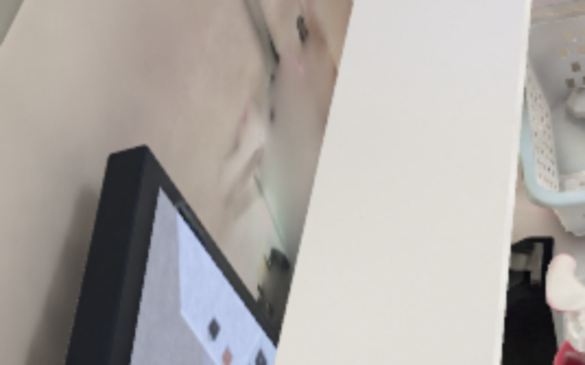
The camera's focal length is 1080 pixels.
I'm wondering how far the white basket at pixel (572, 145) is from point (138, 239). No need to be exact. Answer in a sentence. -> The distance is about 0.50 meters.
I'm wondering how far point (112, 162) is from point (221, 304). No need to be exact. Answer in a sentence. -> The distance is about 0.09 meters.
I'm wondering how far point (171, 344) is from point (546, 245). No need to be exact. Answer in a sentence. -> The distance is about 0.33 meters.
